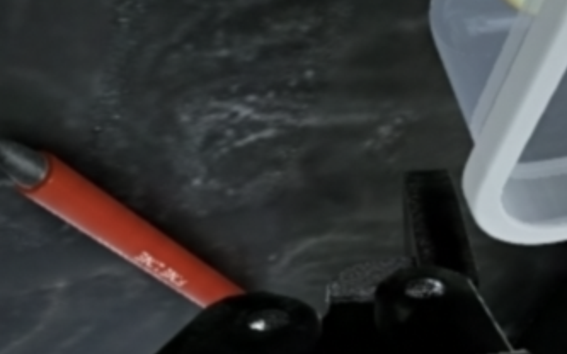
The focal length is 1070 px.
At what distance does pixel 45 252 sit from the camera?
12.41 inches

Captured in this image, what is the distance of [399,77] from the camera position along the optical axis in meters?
0.294

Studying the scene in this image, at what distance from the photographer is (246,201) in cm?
32.4

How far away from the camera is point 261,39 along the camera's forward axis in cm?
26.5

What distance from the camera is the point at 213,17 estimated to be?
0.254 meters

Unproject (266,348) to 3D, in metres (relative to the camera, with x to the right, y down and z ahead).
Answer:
(-0.002, 0.018, 0.113)

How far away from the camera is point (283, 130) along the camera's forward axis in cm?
29.9

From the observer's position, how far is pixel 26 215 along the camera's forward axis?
297 millimetres

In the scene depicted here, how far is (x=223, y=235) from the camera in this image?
337 mm
